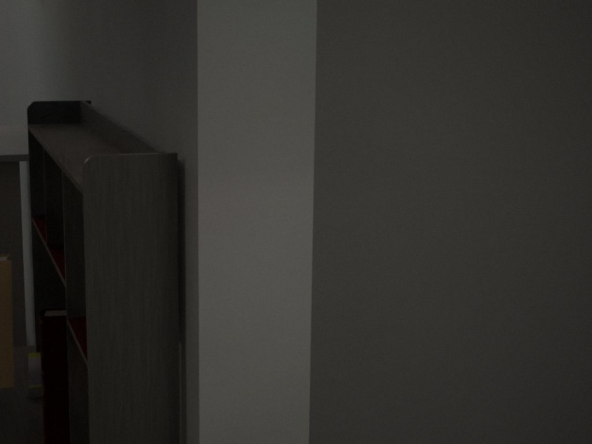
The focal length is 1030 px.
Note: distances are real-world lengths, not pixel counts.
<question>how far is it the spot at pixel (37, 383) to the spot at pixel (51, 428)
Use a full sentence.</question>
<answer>Measured in 3D, the distance from the spot at pixel (37, 383) to the spot at pixel (51, 428) is 0.34 metres.</answer>
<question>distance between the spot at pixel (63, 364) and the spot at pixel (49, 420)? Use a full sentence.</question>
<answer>Going straight from the spot at pixel (63, 364) to the spot at pixel (49, 420) covers 0.11 metres.</answer>
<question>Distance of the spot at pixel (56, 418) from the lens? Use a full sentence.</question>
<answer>The depth of the spot at pixel (56, 418) is 1.92 metres.</answer>
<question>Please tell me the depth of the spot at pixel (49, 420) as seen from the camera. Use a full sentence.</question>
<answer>The depth of the spot at pixel (49, 420) is 1.92 metres.</answer>
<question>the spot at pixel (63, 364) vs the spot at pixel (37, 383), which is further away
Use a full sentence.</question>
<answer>Of the spot at pixel (63, 364) and the spot at pixel (37, 383), the one farther from the camera is the spot at pixel (37, 383).</answer>
